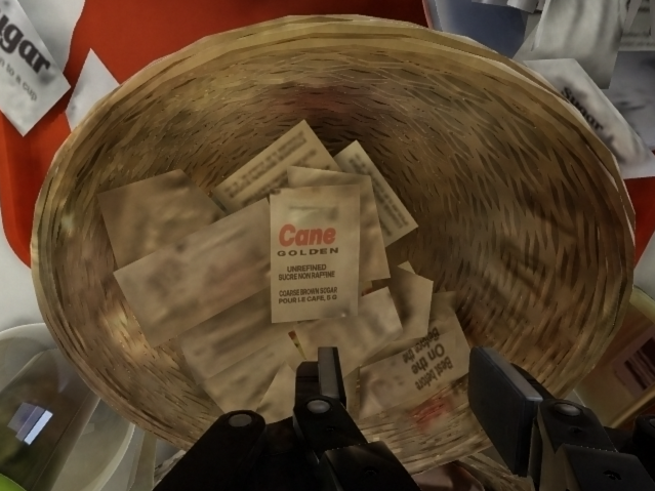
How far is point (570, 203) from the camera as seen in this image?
0.169m

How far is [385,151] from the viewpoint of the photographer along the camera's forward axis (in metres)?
0.234

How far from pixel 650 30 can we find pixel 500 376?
0.508 feet

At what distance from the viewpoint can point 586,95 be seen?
162 millimetres

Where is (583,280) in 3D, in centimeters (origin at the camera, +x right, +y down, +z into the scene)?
(9.8, 1.4, 18.2)

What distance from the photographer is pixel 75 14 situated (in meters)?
0.216

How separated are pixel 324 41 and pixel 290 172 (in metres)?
0.079

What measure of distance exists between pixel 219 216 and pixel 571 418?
0.149 m

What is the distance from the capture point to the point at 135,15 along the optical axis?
0.713 ft

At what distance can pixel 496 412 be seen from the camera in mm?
133

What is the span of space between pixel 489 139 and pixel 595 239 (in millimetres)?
51

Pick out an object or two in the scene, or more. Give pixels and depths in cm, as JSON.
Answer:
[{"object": "brown paper packet", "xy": [312, 282], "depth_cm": 20.7}, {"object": "brown sachet", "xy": [203, 283], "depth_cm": 20.4}]

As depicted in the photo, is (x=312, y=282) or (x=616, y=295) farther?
(x=312, y=282)

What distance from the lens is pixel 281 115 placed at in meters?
0.216

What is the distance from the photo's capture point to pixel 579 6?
6.36 inches

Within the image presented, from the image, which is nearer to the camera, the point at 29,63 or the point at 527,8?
the point at 527,8

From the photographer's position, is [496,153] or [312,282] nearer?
[496,153]

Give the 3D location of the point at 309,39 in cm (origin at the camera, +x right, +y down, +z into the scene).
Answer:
(-0.5, -5.8, 12.8)
